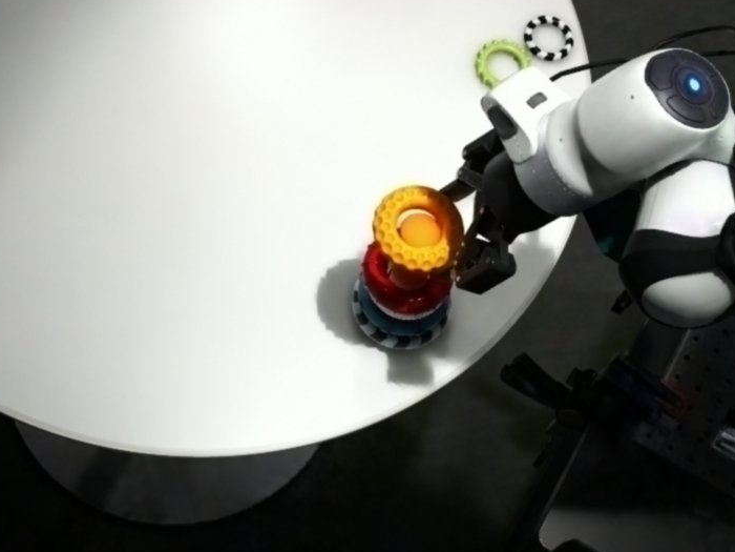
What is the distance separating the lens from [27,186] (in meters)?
1.520

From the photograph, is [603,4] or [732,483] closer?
[732,483]

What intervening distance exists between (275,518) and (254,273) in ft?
3.485

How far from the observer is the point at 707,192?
1109mm

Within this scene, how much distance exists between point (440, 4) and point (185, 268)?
0.454 metres

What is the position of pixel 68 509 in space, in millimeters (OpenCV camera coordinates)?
(-509, 397, 2449)

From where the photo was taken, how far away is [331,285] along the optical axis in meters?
1.532

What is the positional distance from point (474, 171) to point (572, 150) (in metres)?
0.189

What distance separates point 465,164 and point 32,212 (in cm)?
47.6

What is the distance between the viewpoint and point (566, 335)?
2.712 m

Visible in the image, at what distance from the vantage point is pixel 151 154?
1557 mm

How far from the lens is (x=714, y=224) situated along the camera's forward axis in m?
1.084

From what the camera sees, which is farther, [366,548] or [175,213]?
[366,548]

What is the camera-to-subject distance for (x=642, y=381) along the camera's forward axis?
4.906 ft

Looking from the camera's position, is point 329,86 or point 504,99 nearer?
point 504,99

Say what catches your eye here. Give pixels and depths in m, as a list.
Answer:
- light green ring (498, 45): 1.665 m
- orange ring (427, 199): 1.354 m
- red ring (428, 302): 1.421 m

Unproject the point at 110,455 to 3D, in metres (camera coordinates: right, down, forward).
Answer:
(-0.444, 0.310, 2.481)

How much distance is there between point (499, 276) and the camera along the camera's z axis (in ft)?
4.138
